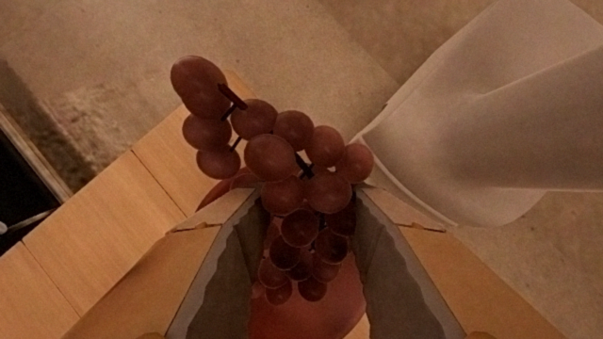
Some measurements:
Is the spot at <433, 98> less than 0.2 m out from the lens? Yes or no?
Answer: No.
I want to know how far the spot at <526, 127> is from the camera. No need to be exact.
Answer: By my estimate, the spot at <526, 127> is 0.22 m from the camera.
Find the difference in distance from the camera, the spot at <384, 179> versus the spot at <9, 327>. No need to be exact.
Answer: In this image, the spot at <384, 179> is behind the spot at <9, 327> by roughly 0.35 m.
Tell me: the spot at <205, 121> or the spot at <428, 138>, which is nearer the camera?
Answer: Out of the spot at <205, 121> and the spot at <428, 138>, closest to the camera is the spot at <205, 121>.
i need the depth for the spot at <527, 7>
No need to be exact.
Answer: The camera sees the spot at <527, 7> at a depth of 0.38 m.
